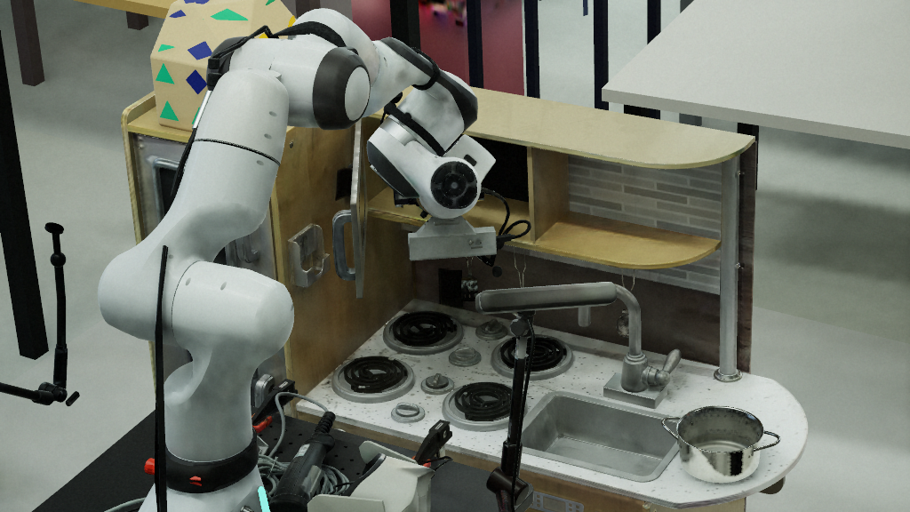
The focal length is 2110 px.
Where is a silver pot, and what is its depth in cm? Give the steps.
Position in the image: (700, 440)
Edge pixels: (679, 455), (765, 430)
Apparent span = √((765 − 679)² + (455 − 430)²) = 90 px
True span ≈ 13.1 cm
Depth = focal length × true span ÷ apparent span = 2110 × 13.1 ÷ 90 = 307.1 cm
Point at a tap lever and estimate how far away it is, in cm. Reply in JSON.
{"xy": [675, 357], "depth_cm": 333.7}
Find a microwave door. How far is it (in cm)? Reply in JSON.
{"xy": [359, 188], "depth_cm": 318.4}
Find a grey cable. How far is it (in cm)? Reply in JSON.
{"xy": [281, 468], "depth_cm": 290.4}
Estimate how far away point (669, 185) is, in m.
3.28
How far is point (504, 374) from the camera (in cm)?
342.2
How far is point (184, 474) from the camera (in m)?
2.62
